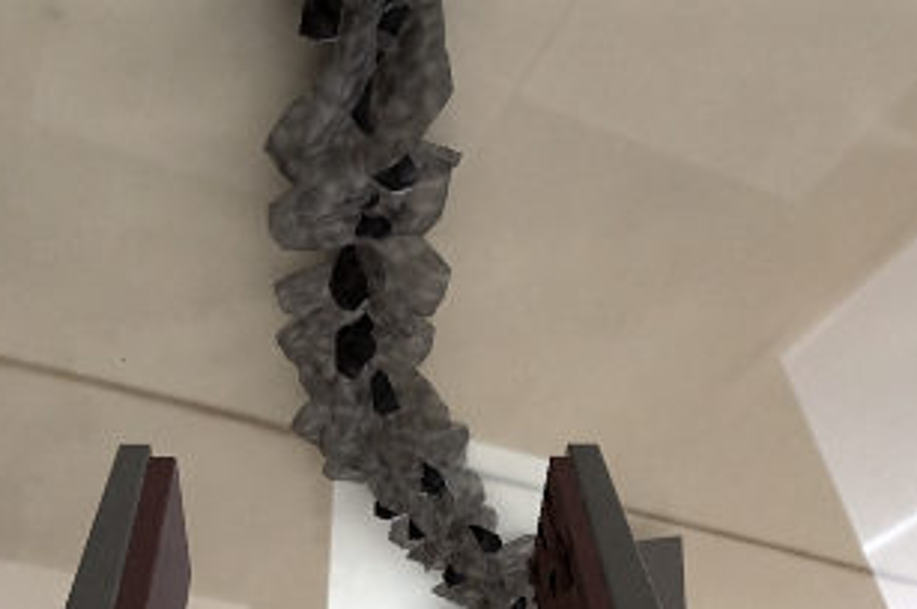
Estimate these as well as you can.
Operator question: is the point at [31, 270] to the gripper's left in this view?
a: Yes b: No
-> a
What forward distance along the tool axis separates the fingertips from the point at [679, 282]?
a: 60 millimetres b: 9 millimetres c: 32 millimetres d: 17 millimetres
-> a
Does the extended centerline of the gripper come within 40 millimetres of the point at [679, 282]?
a: Yes b: No
-> b
How deep is the point at [31, 270] relative to the fingertips, in the gripper's pointing direction?
a: 60 millimetres b: 28 millimetres
-> a
